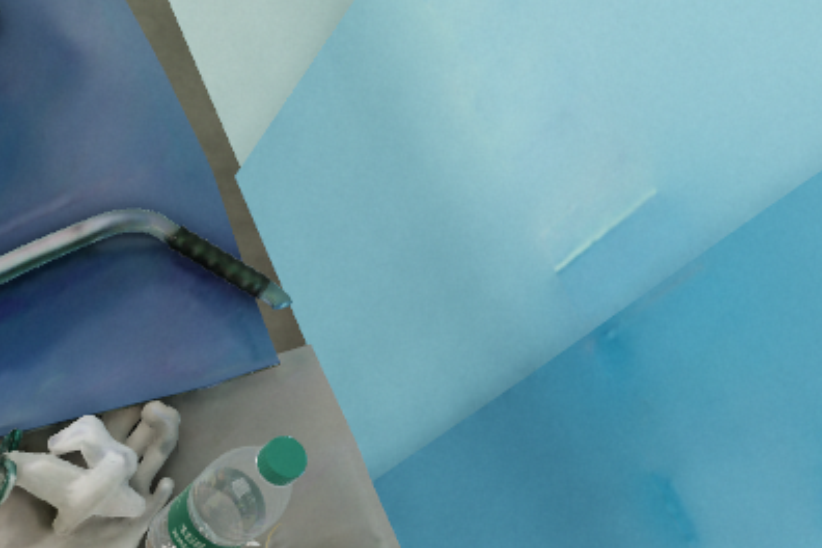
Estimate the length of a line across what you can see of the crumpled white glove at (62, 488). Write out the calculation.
Actual size ≈ 7.3 cm
Opposite edges: (53, 435), (70, 529)
Apparent size = √((70 − 53)² + (529 − 435)²) = 96 px
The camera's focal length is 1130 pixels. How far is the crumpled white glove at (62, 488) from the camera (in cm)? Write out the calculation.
Depth = focal length × actual size / apparent size = 1130 × 7.3 / 96 = 85.9 cm
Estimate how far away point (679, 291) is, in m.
1.322
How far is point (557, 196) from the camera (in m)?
1.465
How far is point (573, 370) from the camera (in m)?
1.492
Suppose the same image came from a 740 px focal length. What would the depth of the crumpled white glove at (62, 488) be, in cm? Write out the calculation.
Depth = focal length × actual size / apparent size = 740 × 7.3 / 96 = 56.3 cm
